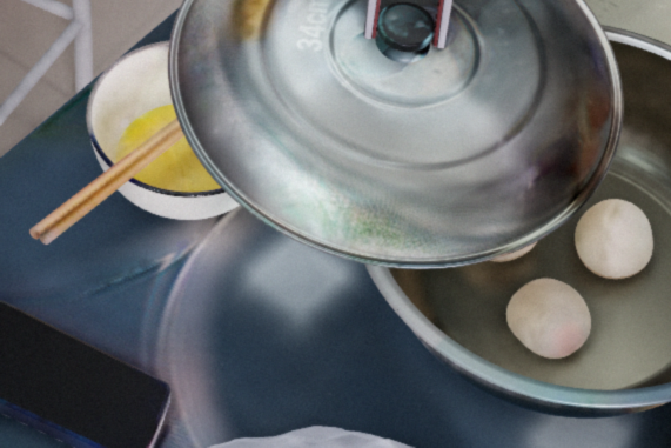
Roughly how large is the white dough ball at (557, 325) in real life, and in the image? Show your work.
True size ≈ 6.2 cm
Endpoints: (520, 288), (579, 347)
Apparent size = √((579 - 520)² + (347 - 288)²) = 83 px
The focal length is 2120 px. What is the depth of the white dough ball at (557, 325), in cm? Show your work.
Depth = focal length × true size / apparent size = 2120 × 6.2 / 83 = 158.4 cm
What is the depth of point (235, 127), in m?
1.474
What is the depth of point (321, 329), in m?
1.582
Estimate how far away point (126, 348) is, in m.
1.552
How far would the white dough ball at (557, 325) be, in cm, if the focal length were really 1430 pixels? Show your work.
Depth = focal length × true size / apparent size = 1430 × 6.2 / 83 = 106.8 cm
